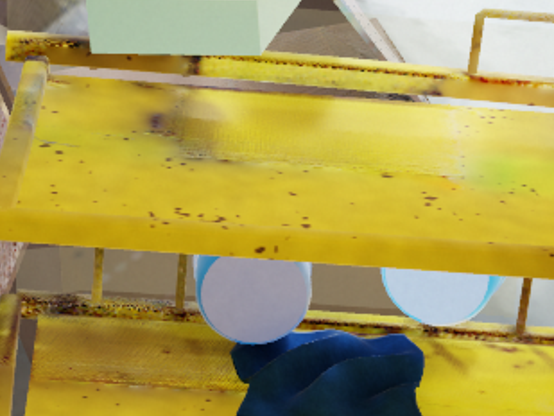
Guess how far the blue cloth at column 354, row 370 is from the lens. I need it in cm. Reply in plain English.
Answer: Looks like 112.9cm.
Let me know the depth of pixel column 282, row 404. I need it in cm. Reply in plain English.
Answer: The depth is 111.5cm.
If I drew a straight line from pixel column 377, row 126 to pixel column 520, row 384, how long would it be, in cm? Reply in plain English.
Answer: They're about 17.2cm apart.
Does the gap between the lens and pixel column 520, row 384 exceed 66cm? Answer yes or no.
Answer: Yes
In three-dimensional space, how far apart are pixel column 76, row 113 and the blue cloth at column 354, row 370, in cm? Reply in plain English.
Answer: I'd say 19.2cm.
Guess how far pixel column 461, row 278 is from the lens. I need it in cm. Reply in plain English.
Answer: Maybe 112.6cm.
